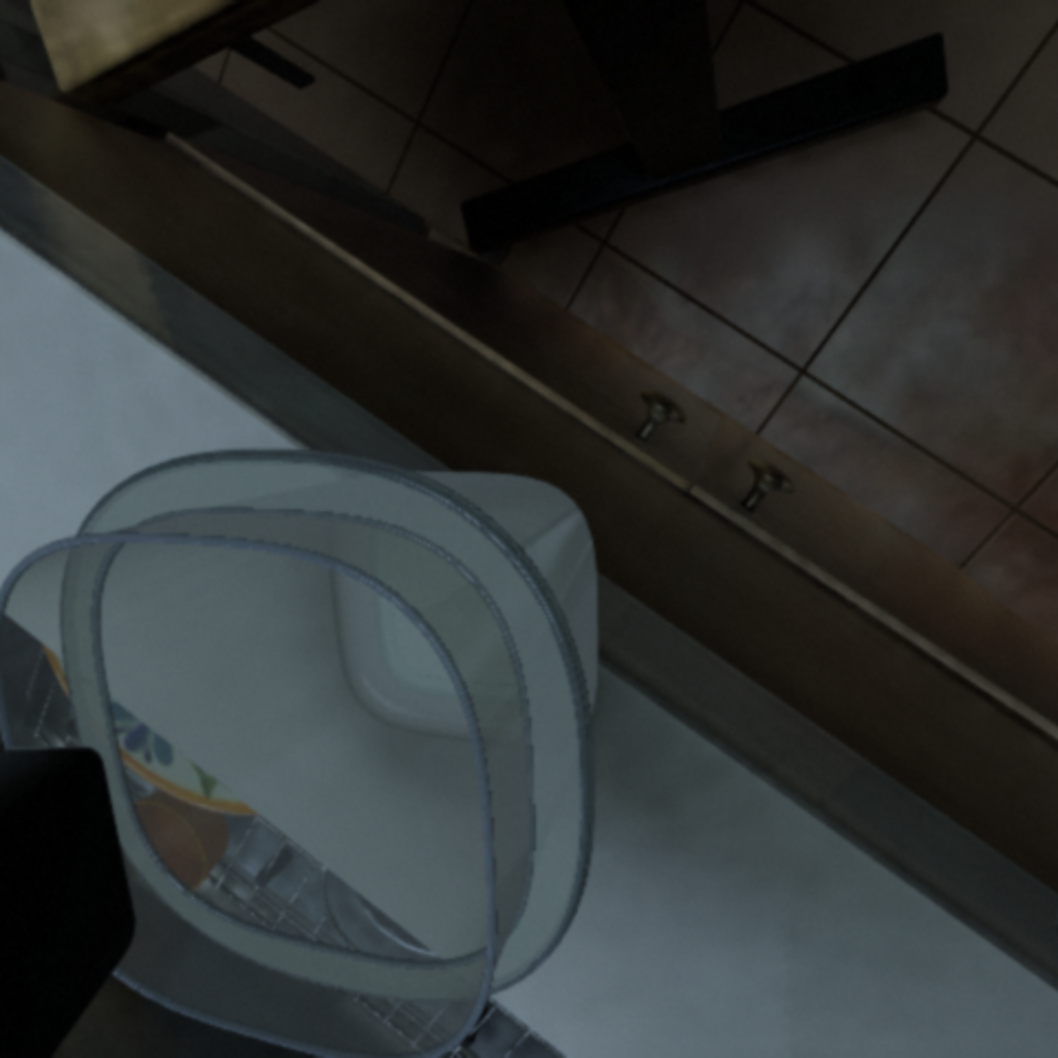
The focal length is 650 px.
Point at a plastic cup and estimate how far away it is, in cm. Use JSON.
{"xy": [239, 715], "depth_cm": 10.9}
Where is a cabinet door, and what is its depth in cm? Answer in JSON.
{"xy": [649, 435], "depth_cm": 39.9}
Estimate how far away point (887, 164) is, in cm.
84.7
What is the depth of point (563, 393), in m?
0.388
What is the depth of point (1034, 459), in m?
0.879
